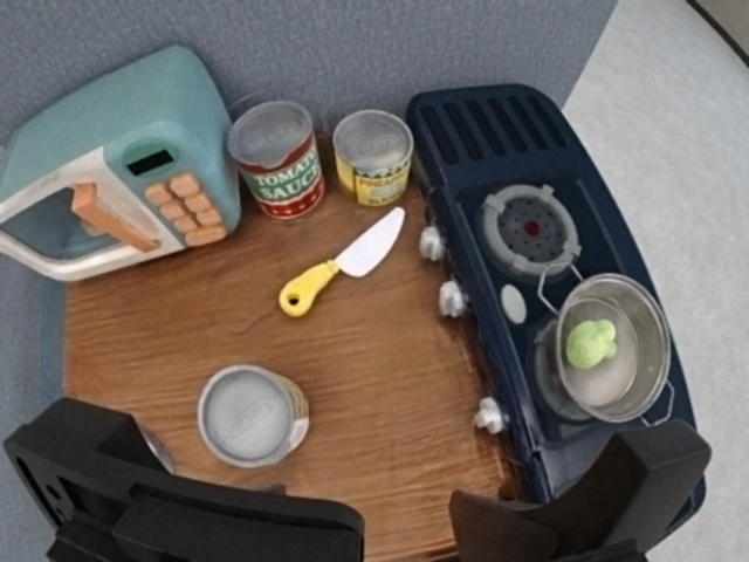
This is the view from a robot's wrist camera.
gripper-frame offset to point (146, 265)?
Left 21.7 cm, up 5.9 cm and forward 18.4 cm

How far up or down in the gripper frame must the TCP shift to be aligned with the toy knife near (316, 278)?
Up 5.2 cm

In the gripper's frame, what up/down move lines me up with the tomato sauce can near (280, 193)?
Up 11.8 cm

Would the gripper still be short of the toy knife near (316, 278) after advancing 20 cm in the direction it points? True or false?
False

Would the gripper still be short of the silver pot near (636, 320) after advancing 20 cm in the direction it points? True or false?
False

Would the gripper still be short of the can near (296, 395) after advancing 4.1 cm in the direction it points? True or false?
True

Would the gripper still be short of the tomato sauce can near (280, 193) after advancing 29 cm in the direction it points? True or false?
False

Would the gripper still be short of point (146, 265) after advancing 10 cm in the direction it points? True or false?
True

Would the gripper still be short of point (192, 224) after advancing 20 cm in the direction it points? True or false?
False

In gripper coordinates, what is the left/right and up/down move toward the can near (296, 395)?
Left 5.2 cm and down 1.2 cm

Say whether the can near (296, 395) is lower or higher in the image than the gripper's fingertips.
Higher

